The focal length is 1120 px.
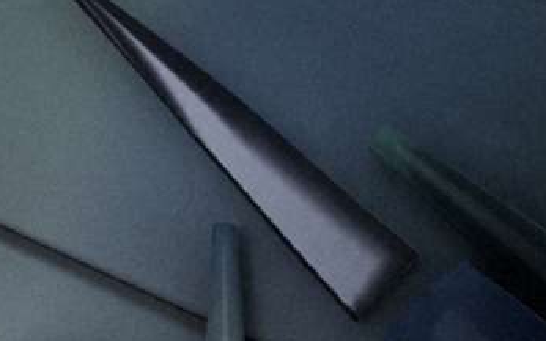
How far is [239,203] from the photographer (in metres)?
0.122

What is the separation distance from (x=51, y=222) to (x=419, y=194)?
0.040m

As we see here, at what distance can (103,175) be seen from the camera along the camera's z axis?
0.123 metres

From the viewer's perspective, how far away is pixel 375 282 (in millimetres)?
117

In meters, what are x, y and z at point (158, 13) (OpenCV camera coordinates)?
(-0.014, -0.019, 0.131)

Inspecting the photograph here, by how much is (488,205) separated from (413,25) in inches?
1.03

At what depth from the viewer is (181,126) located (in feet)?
0.412

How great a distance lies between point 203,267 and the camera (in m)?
0.119

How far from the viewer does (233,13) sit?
0.432 ft

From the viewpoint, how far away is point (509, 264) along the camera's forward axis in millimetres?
116

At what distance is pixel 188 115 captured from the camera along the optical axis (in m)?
0.123

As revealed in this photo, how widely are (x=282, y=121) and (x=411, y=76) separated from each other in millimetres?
16

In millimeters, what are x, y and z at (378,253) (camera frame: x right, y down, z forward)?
(11, 9, 118)

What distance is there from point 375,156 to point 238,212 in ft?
0.053

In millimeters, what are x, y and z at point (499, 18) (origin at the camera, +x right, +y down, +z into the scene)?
(27, -18, 133)

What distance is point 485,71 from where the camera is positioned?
0.427 ft

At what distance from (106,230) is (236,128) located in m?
0.018
